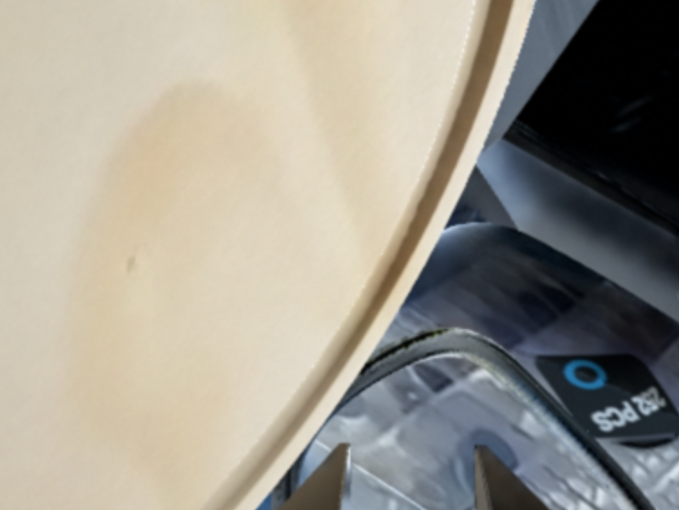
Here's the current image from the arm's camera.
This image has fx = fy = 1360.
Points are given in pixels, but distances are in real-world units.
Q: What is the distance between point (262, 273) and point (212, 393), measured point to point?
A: 23 millimeters.
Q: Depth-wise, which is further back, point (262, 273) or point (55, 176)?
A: Point (262, 273).
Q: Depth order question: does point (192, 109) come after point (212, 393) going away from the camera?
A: No.
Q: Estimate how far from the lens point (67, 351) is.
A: 180 millimeters.
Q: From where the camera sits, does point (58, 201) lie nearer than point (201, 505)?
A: Yes.
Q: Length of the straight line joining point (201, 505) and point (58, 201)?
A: 106 millimeters.
